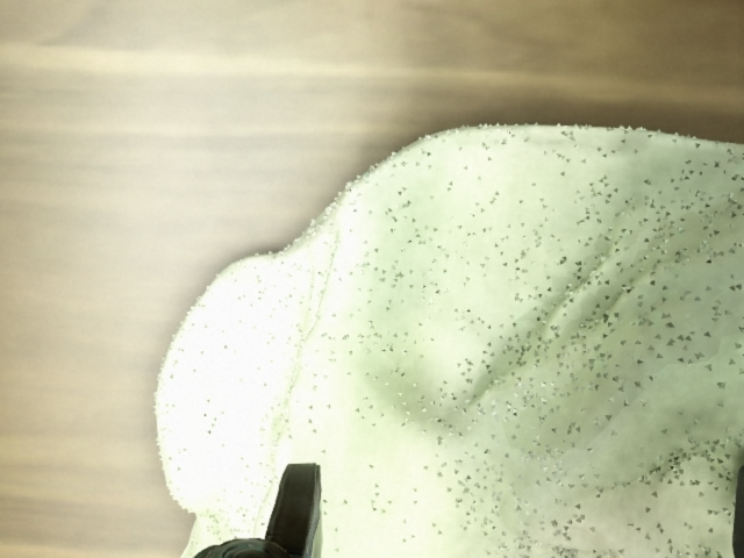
How far to the left or right of where the gripper is pointing is pixel 671,73? -> 6.0 cm right
how to center the jaws on pixel 672,31? left or right, up or down, how much -> 6.0 cm right, then 10.6 cm up
What is the lateral distance, with direction, from the gripper tips to pixel 520,344? -> 0.7 cm right
how far forward along the approach axis is pixel 520,344 relative to the finger tips -> ~4.0 cm
